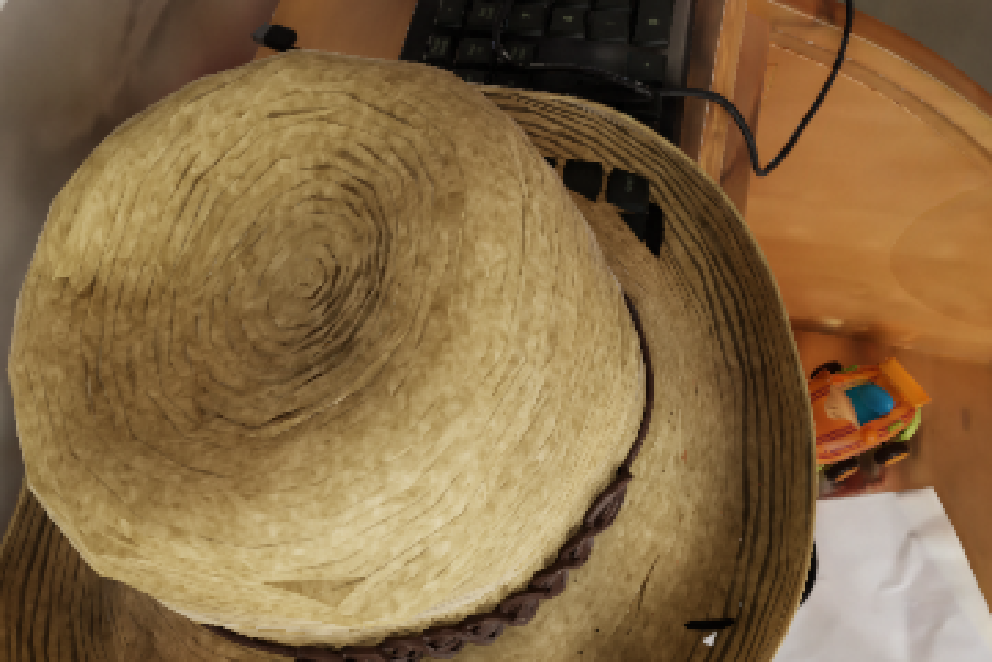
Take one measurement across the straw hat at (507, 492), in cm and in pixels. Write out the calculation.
Physical size ≈ 24.2 cm
Edges: (19, 439), (815, 527)
Apparent size = √((815 − 19)² + (527 − 439)²) = 801 px
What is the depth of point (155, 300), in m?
0.226
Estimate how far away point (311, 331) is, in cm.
20.1
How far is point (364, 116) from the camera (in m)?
0.217
